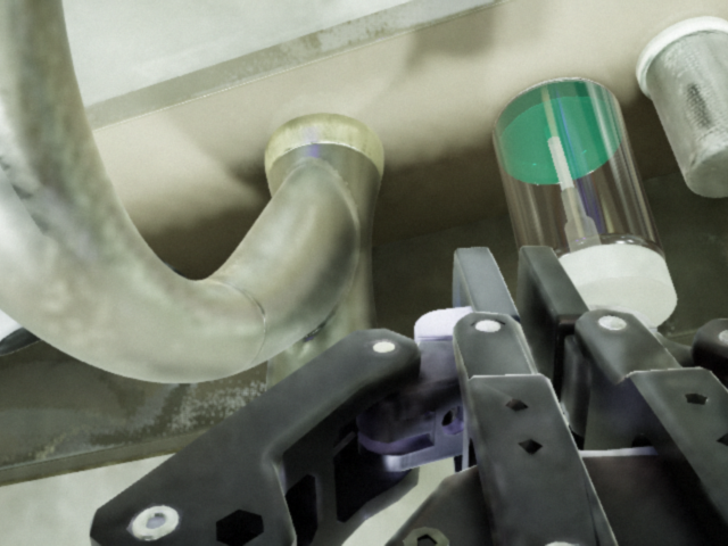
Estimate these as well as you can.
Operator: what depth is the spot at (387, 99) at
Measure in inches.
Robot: 14.1 inches
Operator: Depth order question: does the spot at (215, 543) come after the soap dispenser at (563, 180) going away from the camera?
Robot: No
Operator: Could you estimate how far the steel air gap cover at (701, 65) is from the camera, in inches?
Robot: 12.3 inches
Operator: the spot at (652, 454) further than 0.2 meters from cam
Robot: No
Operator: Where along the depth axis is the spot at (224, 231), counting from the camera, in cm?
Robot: 43.8 centimeters
